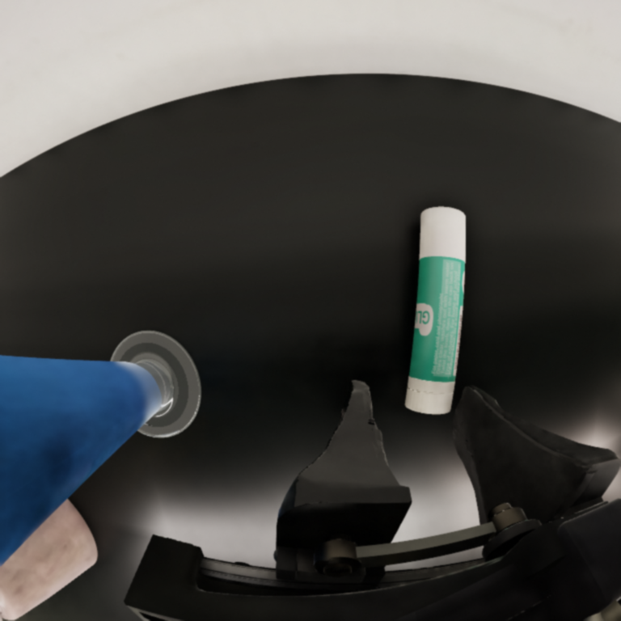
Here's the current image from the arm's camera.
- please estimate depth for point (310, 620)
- roughly 3.1 cm
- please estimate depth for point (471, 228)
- roughly 13.1 cm
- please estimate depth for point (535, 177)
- roughly 13.1 cm
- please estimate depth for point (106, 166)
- roughly 13.5 cm
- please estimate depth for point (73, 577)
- roughly 10.3 cm
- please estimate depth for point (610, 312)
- roughly 12.8 cm
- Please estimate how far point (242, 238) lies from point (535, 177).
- roughly 15.7 cm
